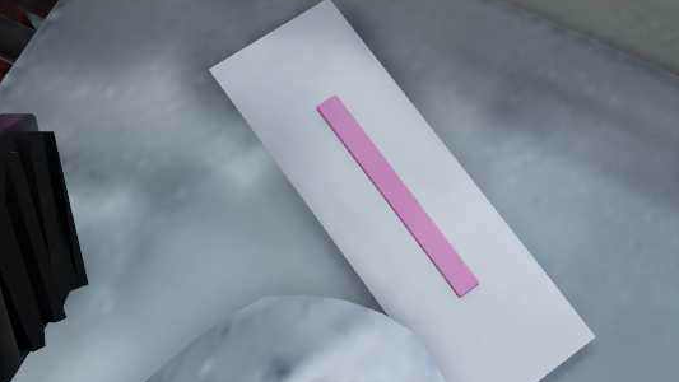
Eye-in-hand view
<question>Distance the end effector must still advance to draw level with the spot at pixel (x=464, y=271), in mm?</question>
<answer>Looks like 47 millimetres.</answer>
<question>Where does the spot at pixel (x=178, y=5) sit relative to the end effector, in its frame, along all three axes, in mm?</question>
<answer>To get to the spot at pixel (x=178, y=5): 53 millimetres left, 8 millimetres up and 92 millimetres forward.</answer>
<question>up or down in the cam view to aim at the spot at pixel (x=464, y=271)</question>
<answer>In the picture, down.</answer>
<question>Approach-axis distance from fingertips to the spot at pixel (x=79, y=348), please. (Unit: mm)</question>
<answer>Still 41 millimetres.</answer>
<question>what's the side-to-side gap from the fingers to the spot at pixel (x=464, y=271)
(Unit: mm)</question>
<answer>About 9 millimetres right.</answer>
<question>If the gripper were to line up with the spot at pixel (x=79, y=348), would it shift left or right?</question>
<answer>Hmm, left.</answer>
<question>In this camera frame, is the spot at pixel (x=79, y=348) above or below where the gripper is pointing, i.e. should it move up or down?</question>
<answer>Shift down, then it points at the spot at pixel (x=79, y=348).</answer>
